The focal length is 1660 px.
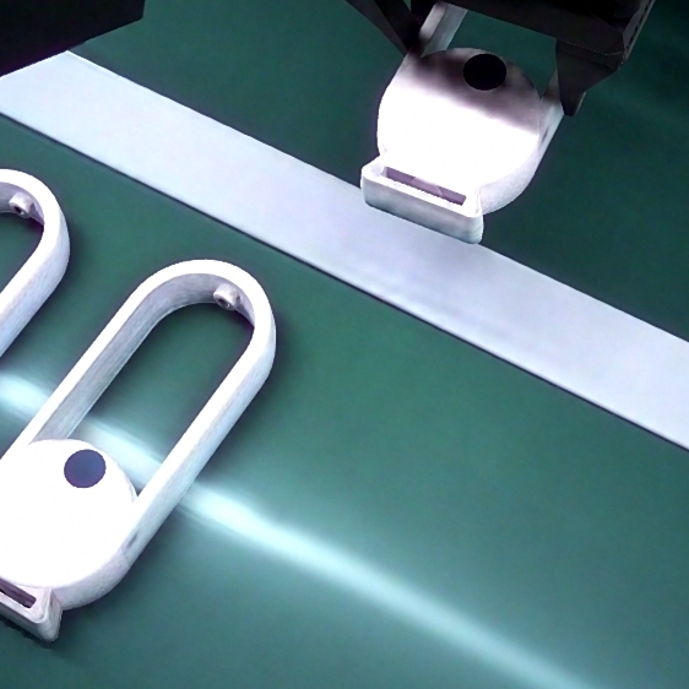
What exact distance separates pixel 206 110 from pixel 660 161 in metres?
0.177

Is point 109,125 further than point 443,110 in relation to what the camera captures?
Yes

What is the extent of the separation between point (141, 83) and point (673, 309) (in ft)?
0.748

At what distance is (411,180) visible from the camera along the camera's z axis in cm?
52.6

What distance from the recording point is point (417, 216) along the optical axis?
52.9 cm

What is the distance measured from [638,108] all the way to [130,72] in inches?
7.91

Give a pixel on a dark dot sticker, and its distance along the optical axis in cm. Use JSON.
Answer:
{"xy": [79, 475], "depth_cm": 53.9}

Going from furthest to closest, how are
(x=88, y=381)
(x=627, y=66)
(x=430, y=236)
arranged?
(x=627, y=66) > (x=430, y=236) > (x=88, y=381)

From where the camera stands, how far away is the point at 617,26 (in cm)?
46.0

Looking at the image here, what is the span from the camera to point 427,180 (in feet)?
1.712

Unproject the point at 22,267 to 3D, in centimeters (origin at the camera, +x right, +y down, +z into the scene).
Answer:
(-11.3, -2.7, 58.2)

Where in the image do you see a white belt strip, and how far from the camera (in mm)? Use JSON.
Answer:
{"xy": [578, 326], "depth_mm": 582}

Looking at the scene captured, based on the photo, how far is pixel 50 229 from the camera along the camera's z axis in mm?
590

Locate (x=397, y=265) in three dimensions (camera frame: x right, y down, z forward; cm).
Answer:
(1.9, -2.9, 59.8)

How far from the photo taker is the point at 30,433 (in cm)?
54.9

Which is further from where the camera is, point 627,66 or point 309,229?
point 627,66

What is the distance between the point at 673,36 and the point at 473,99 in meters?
0.160

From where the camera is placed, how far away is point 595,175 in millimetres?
627

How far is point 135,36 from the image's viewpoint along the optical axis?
26.46 inches
